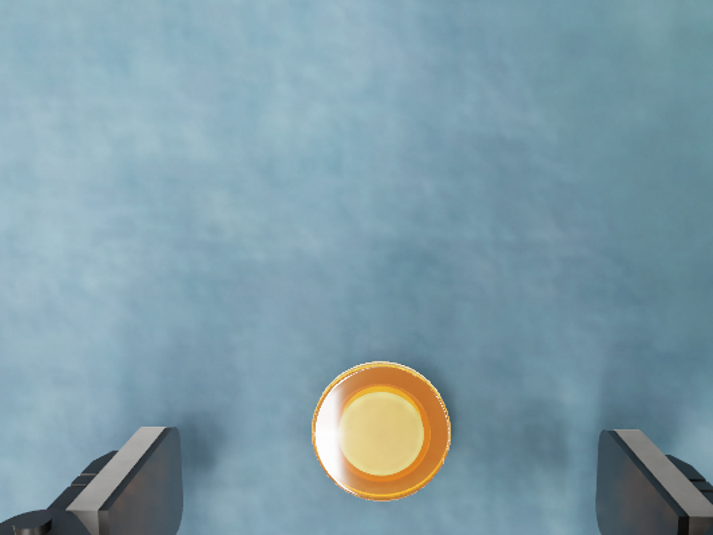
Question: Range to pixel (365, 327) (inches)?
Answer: 5.9 in

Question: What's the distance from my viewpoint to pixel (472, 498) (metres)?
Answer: 0.152 m

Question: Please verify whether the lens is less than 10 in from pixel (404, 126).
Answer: Yes

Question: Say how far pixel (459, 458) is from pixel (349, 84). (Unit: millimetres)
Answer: 84 mm

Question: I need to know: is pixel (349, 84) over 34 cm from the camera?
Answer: No

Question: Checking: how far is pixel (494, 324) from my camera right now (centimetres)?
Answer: 14.9 cm

